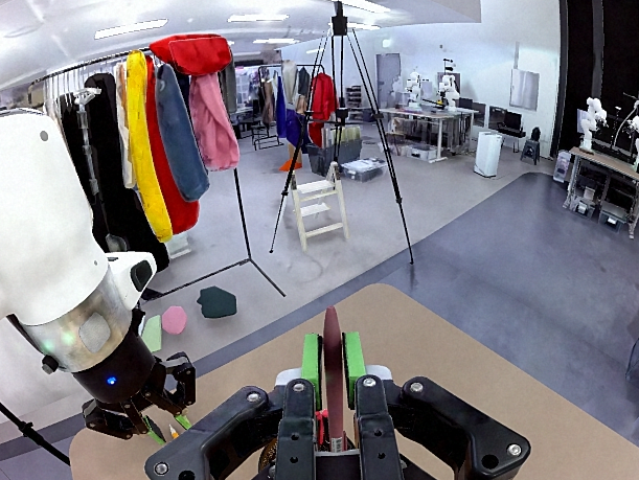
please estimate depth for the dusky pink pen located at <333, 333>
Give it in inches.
Approximately 5.7in
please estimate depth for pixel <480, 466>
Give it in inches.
Approximately 2.5in
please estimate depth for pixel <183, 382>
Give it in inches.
Approximately 9.9in
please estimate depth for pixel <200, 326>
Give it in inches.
Approximately 63.7in
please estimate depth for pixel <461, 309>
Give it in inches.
Approximately 63.5in
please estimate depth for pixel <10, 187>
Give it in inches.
Approximately 3.6in
